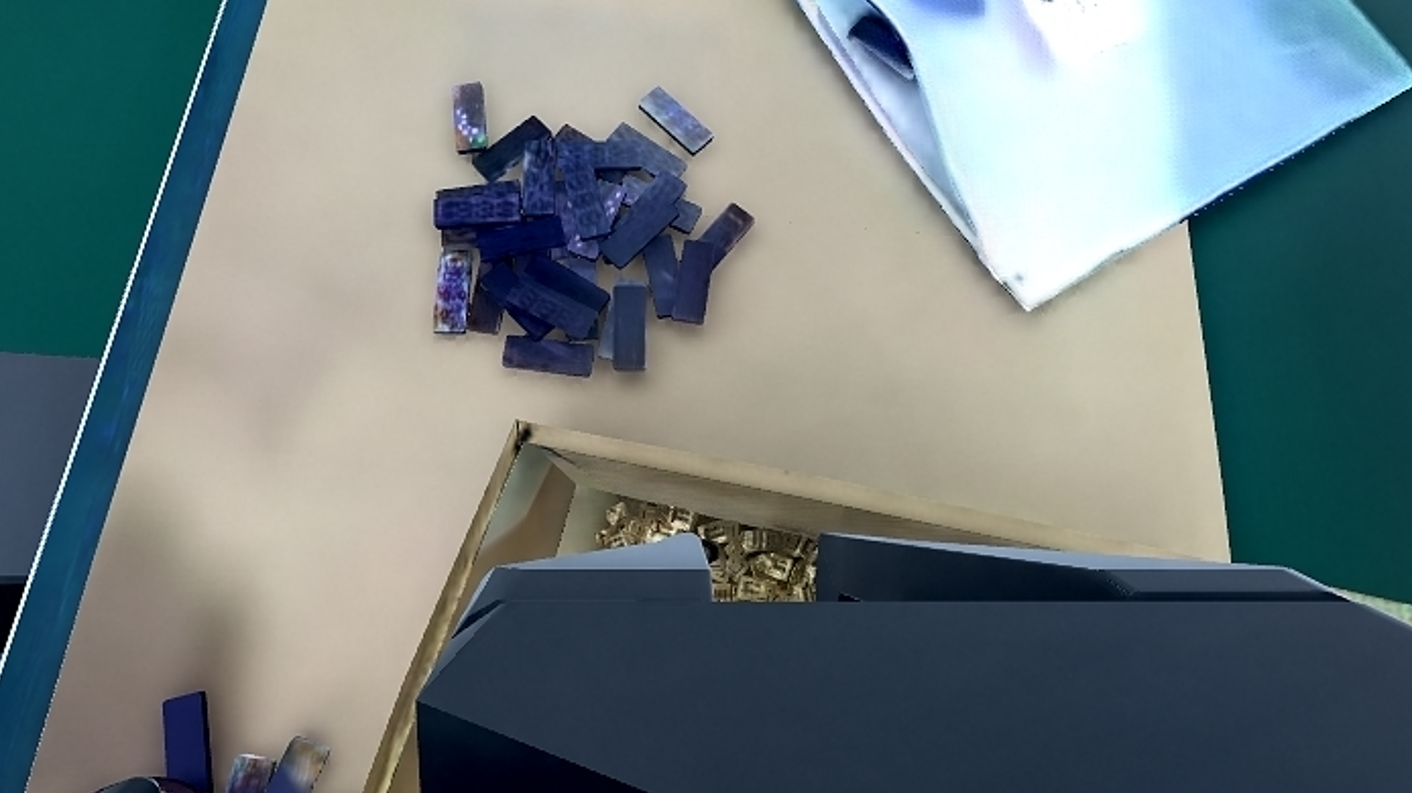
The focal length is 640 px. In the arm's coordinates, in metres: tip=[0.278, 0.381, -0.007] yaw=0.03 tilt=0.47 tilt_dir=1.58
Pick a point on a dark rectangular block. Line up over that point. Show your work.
Dark rectangular block: at (629, 338)
Spot straight below the gripper: (723, 568)
Gap right in the picture: about -0.027 m
Gap up in the picture: about 0.069 m
Picture right, in the arm's axes = (cos(yaw), sin(yaw)) = (cos(0.03), sin(0.03)) = (1.000, 0.030)
Picture up, in the arm's axes = (-sin(yaw), cos(yaw)) = (-0.030, 1.000)
Move = gap right * picture right + gap up * picture up = -0.027 * (1.000, 0.030) + 0.069 * (-0.030, 1.000) = (-0.029, 0.068) m
Goal = tip + move = (0.278, 0.381) + (-0.029, 0.068) = (0.249, 0.449) m
Length of the move = sqrt((-0.029)^2 + 0.068^2) = 0.074 m
Lined up before moving (within 0.02 m)? 0.074 >= 0.02, so no
